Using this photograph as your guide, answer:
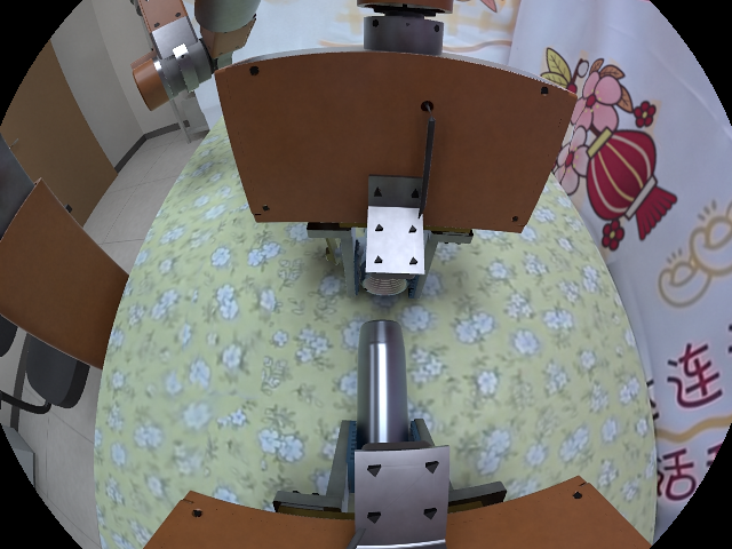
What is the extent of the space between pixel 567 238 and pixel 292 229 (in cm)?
32.6

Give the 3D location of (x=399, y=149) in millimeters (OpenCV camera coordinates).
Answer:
(15, -55, 109)

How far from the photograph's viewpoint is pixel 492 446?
6.42 inches

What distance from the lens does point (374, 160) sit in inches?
4.51

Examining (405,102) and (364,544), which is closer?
(364,544)

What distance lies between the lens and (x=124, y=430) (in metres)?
0.156

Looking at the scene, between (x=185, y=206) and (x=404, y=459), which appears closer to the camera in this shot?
(x=404, y=459)

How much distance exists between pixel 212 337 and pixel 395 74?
23.7 centimetres

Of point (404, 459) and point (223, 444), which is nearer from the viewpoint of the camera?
point (404, 459)

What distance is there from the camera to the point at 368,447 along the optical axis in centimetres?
7.3

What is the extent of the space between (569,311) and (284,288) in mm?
280

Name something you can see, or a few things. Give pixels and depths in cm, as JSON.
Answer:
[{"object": "silver steel pipe", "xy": [388, 426], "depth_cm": 13.8}]

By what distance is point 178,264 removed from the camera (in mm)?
254

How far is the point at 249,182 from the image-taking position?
124mm

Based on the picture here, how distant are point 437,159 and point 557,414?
0.223 metres

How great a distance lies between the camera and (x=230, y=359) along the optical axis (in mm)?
202

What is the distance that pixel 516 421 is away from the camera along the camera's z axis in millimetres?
172

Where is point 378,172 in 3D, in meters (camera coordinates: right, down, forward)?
(0.006, -0.047, 0.119)
